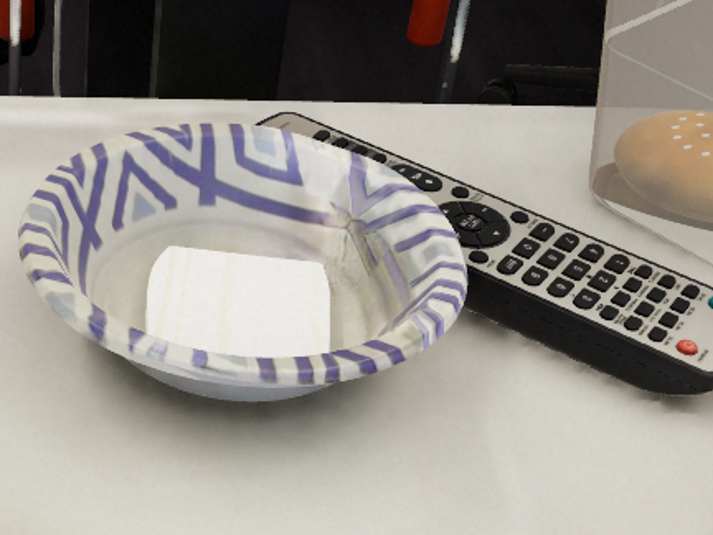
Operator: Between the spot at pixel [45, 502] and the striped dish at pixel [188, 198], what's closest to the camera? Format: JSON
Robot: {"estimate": "spot at pixel [45, 502]"}
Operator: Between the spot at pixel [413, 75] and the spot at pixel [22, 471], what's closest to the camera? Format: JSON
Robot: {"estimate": "spot at pixel [22, 471]"}
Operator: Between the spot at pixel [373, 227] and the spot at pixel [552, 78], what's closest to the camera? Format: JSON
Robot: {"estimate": "spot at pixel [373, 227]"}
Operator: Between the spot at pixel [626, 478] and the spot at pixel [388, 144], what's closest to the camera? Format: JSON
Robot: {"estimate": "spot at pixel [626, 478]"}
